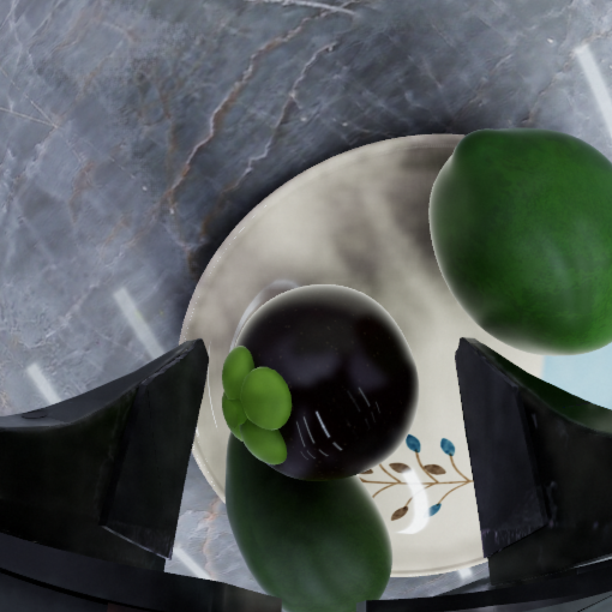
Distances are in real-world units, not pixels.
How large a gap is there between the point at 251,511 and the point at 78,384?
0.354 ft

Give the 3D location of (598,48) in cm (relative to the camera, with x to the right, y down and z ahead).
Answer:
(11.7, -10.4, 13.7)

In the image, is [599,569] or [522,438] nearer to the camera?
[599,569]

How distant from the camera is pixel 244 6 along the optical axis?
0.145 m

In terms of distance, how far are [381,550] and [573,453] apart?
10.5cm

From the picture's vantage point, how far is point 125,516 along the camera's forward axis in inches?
3.52

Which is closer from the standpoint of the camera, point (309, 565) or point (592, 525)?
point (592, 525)

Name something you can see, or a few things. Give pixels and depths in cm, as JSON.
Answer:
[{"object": "dark purple mangosteen", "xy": [322, 383], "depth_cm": 11.7}, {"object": "large green fruit", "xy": [523, 205], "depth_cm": 9.8}]

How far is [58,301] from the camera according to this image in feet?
0.615

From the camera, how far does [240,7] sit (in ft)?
0.475

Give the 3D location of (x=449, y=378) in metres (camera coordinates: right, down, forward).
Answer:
(0.058, 0.030, 0.179)

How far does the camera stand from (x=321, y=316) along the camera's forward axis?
126mm

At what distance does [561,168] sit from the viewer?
95 mm

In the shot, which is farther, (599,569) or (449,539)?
(449,539)

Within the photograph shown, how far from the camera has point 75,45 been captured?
0.496 feet

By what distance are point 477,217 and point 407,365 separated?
0.155 ft

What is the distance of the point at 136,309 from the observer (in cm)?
18.5

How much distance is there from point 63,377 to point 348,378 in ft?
0.504
